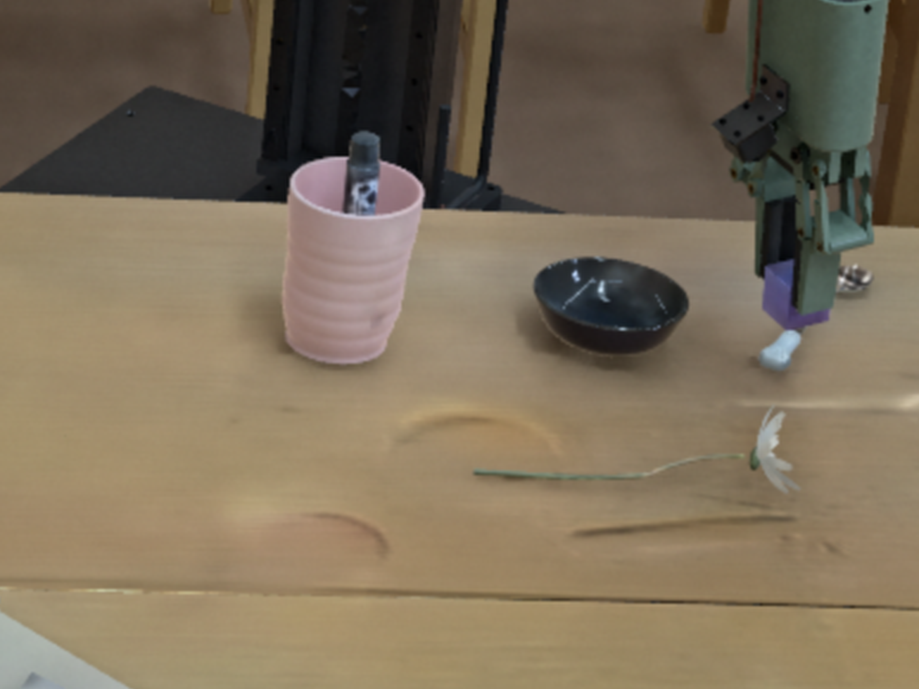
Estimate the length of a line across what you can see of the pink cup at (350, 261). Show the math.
Actual size ≈ 6.8 cm
Opposite edges: (287, 253), (405, 268)
Size in pixels = √((405 - 287)² + (268 - 253)²) = 119 px
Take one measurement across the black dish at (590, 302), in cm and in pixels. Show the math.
Actual size ≈ 9.0 cm
Opposite edges: (539, 306), (688, 306)
Size in pixels = 688 - 539 = 149 px
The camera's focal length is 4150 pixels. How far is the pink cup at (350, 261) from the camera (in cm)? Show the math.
Depth = focal length · actual size / size in pixels = 4150 · 6.8 / 119 = 237.1 cm
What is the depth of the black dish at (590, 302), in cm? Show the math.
Depth = focal length · actual size / size in pixels = 4150 · 9.0 / 149 = 250.7 cm
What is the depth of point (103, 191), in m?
3.388
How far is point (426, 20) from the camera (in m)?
3.213
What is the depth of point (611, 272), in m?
2.487
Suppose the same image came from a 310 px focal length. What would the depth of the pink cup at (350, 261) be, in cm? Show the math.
Depth = focal length · actual size / size in pixels = 310 · 6.8 / 119 = 17.7 cm
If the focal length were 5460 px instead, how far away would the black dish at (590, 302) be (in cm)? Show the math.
Depth = focal length · actual size / size in pixels = 5460 · 9.0 / 149 = 329.8 cm
